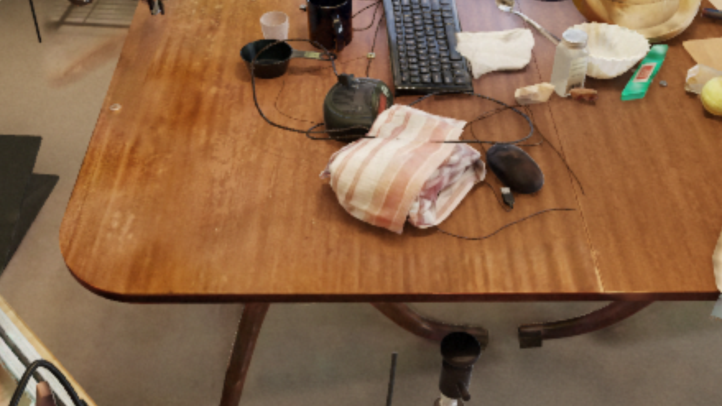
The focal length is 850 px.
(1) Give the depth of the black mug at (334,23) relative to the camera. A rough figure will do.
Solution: Around 1.5 m.
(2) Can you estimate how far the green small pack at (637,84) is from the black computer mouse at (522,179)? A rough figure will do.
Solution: Around 0.3 m.
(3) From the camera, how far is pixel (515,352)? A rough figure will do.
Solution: Around 2.1 m.
